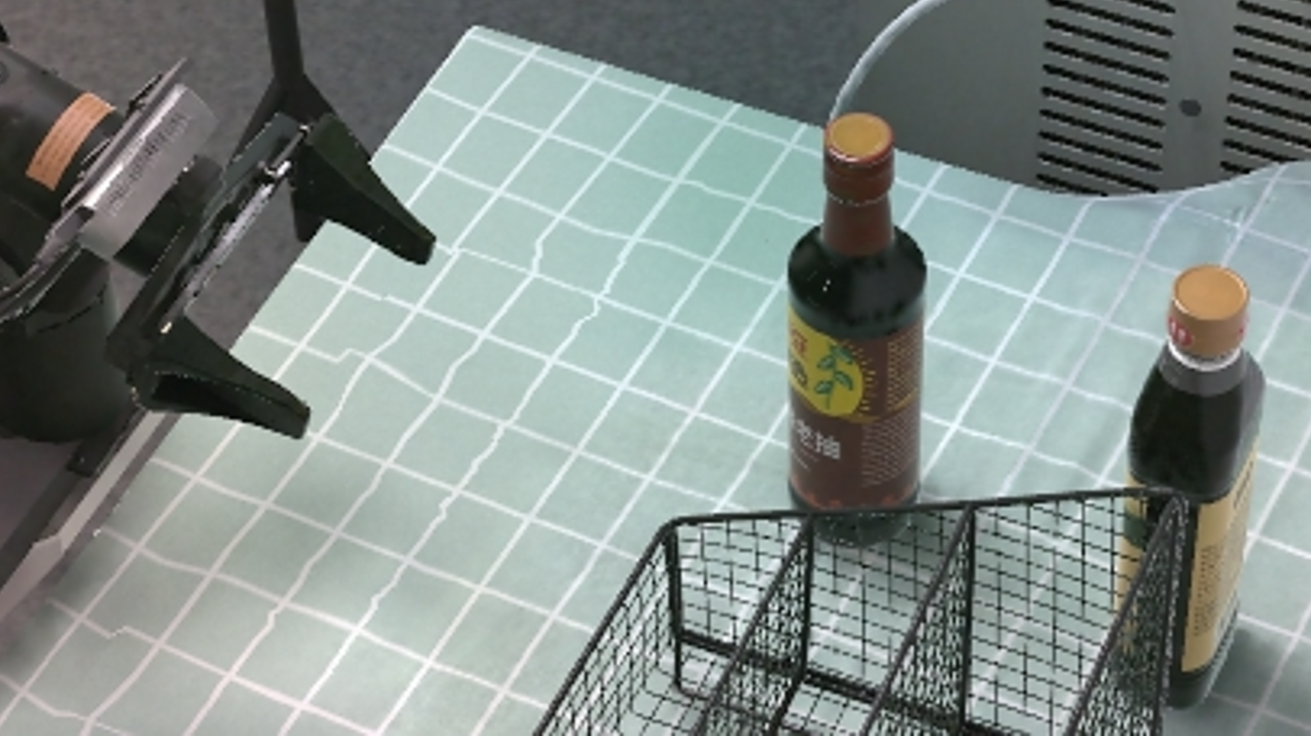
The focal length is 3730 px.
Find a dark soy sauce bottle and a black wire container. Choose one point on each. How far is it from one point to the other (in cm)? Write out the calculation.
Dark soy sauce bottle: pixel (837, 343), depth ≈ 165.7 cm
Black wire container: pixel (805, 531), depth ≈ 157.0 cm
Offset in the image plane ≈ 7.6 cm
Depth offset = 165.7 - 157.0 = 8.7 cm
Distance = √(offset in the image plane² + depth offset²) = √(7.6² + 8.7²) = 11.6 cm
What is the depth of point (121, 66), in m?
3.105
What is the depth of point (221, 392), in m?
1.617
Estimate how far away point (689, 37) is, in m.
3.120
